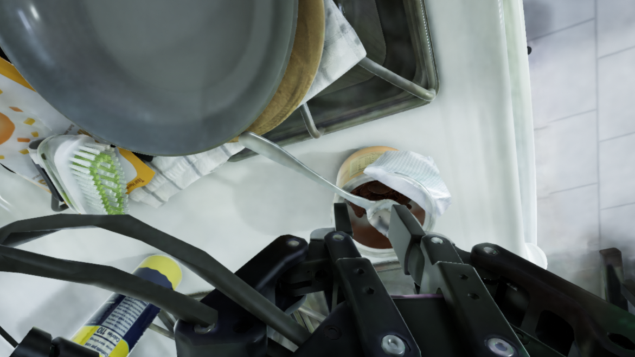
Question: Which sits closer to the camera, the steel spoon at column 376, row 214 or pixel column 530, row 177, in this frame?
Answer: The steel spoon at column 376, row 214

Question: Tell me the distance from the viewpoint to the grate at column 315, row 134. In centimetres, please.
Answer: 25.8 centimetres

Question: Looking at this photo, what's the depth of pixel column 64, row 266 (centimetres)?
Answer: 7.0 centimetres

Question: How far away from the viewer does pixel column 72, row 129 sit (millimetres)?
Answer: 263 millimetres

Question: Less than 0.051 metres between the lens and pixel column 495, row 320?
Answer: Nope

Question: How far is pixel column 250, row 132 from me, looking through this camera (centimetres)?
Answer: 20.7 centimetres

